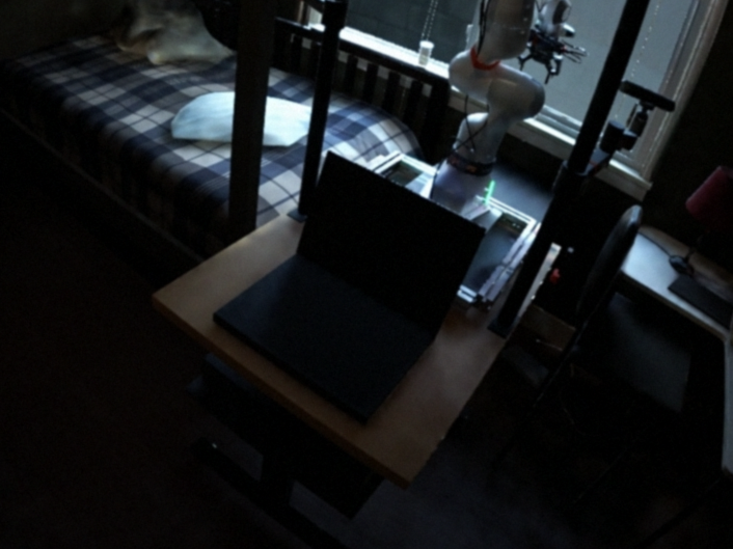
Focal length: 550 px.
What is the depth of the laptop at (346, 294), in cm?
102.6
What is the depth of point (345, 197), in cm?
110.8
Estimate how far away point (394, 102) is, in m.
2.160
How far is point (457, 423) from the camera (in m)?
1.862
